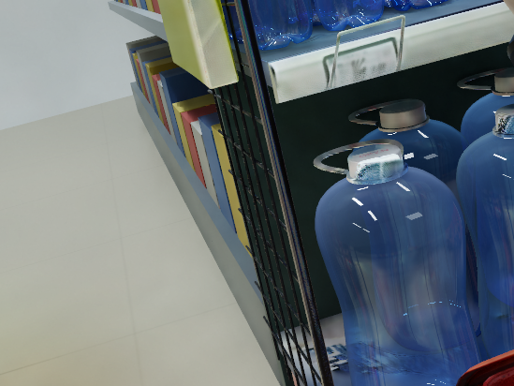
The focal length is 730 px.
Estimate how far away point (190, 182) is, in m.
1.712
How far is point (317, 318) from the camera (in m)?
0.622
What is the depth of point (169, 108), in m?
1.971
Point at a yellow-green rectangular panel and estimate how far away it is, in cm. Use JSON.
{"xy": [189, 19], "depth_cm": 59.5}
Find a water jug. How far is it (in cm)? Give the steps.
Pixel: (411, 363)
Opposite edges: (341, 310), (466, 281)
Apparent size = sqrt((466 - 341)^2 + (310 - 281)^2) = 128 px
Real size: about 11.5 cm
Distance from the camera = focal length * real size / apparent size = 730 * 11.5 / 128 = 65.6 cm
